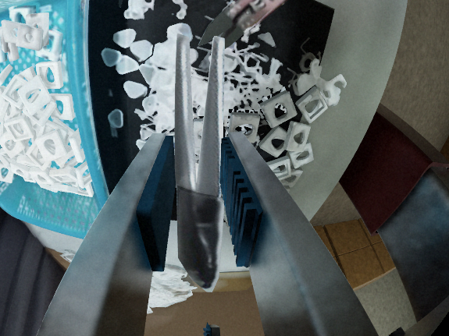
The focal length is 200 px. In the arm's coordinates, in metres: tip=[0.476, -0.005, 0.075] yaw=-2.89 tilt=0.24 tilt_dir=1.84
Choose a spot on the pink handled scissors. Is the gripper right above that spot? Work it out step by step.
Pink handled scissors: pixel (240, 23)
Going straight down, the gripper lands at: (195, 83)
Error right in the image ≈ 0.035 m
Error up in the image ≈ 0.053 m
Image right, in the arm's axes = (cos(yaw), sin(yaw)) = (cos(-2.89), sin(-2.89)) = (-0.969, -0.249)
Image up, in the arm's axes = (-sin(yaw), cos(yaw)) = (0.249, -0.969)
Move = error right · image right + error up · image up = 0.035 · (-0.969, -0.249) + 0.053 · (0.249, -0.969) = (-0.021, -0.060) m
New position = tip + move = (0.476, -0.005) + (-0.021, -0.060) = (0.455, -0.065) m
Distance to move = √((-0.021)² + (-0.060)²) = 0.064 m
Lined up (within 0.02 m)? 0.064 ≥ 0.02, so no
